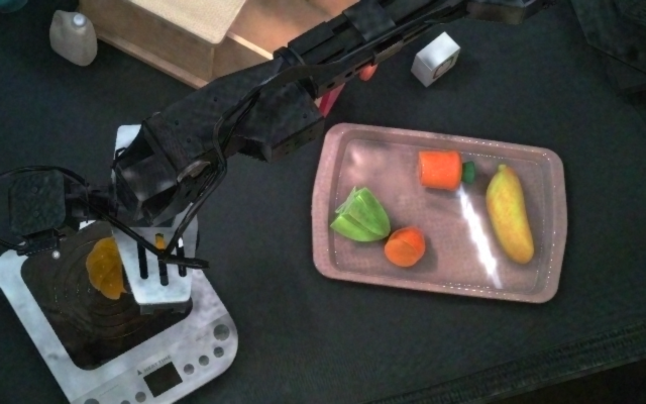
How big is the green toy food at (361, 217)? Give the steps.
Actual size ≈ 4.7 cm
Endpoints: (343, 203), (384, 237)
Size in pixels = √((384 - 343)² + (237 - 203)²) = 53 px
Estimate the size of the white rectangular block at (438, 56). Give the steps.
Actual size ≈ 4.9 cm
Endpoints: (415, 75), (456, 42)
Size in pixels = √((456 - 415)² + (75 - 42)²) = 53 px
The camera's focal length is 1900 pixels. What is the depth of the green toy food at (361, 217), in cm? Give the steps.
Distance = focal length × actual size / size in pixels = 1900 × 4.7 / 53 = 168.5 cm
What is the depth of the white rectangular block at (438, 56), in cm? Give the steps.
Distance = focal length × actual size / size in pixels = 1900 × 4.9 / 53 = 175.7 cm
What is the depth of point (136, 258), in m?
1.44
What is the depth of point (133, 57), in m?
1.72
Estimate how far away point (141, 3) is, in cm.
161.5
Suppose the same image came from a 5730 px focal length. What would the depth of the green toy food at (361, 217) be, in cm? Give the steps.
Distance = focal length × actual size / size in pixels = 5730 × 4.7 / 53 = 508.1 cm
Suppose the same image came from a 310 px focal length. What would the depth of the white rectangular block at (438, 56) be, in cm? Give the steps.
Distance = focal length × actual size / size in pixels = 310 × 4.9 / 53 = 28.7 cm
